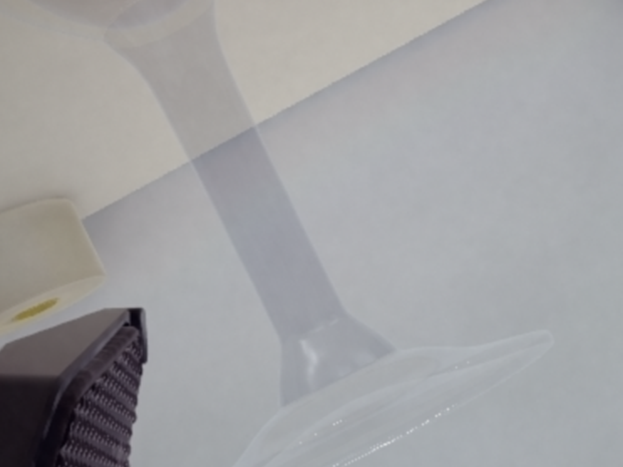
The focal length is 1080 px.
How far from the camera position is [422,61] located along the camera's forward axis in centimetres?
72.3

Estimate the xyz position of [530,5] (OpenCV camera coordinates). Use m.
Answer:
(0.144, -0.150, 0.710)

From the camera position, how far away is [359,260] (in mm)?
729

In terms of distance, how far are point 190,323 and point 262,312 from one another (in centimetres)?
5.2

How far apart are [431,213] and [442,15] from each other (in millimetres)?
129

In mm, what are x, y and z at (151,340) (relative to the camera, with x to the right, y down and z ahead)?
(-112, 75, 756)

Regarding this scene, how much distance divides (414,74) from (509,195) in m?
0.103

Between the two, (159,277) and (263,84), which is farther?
(159,277)

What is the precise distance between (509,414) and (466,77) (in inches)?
8.86

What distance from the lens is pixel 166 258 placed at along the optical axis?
0.756 metres

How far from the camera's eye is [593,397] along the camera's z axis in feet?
2.283

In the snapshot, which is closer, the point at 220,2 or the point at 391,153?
the point at 220,2

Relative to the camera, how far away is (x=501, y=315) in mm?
709

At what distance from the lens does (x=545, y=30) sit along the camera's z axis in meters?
0.708

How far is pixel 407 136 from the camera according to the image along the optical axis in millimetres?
724

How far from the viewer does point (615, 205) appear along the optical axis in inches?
27.40

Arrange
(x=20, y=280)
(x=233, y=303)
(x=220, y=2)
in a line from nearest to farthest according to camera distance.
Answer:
(x=220, y=2), (x=20, y=280), (x=233, y=303)
